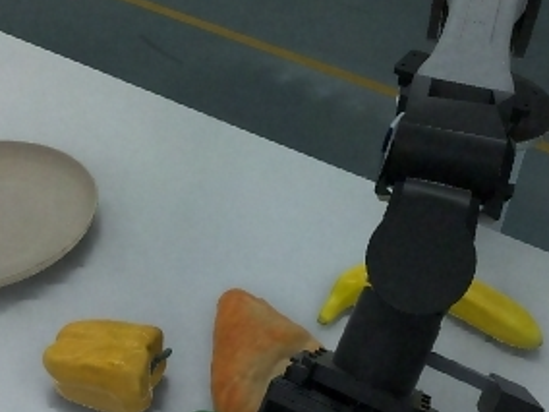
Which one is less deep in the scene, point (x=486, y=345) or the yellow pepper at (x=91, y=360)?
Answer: the yellow pepper at (x=91, y=360)
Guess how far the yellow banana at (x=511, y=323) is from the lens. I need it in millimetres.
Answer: 587 millimetres
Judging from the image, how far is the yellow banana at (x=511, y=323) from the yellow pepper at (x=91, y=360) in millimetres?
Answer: 347 millimetres
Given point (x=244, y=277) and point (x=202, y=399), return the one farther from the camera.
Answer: point (x=244, y=277)
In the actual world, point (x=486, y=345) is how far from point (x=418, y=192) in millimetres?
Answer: 297 millimetres
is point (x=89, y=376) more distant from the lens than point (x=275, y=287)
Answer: no
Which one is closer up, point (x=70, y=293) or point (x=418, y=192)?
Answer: point (x=418, y=192)
